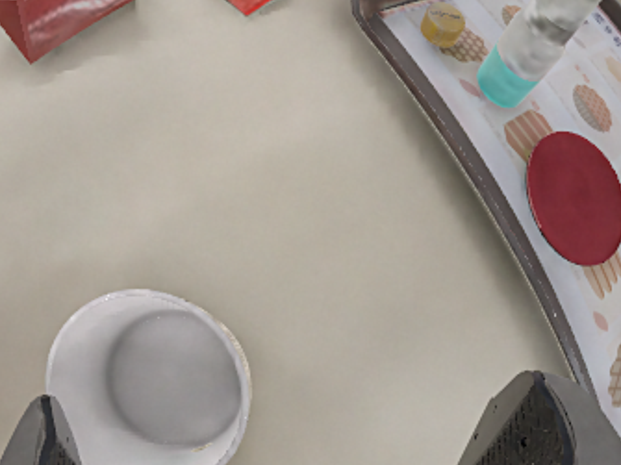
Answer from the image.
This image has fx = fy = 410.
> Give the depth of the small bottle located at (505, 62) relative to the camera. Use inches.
8.2 inches
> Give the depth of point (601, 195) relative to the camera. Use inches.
9.0 inches
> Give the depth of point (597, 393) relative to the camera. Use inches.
7.9 inches
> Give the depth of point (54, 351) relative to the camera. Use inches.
5.1 inches
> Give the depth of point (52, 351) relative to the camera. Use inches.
5.1 inches
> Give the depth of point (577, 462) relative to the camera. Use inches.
2.0 inches
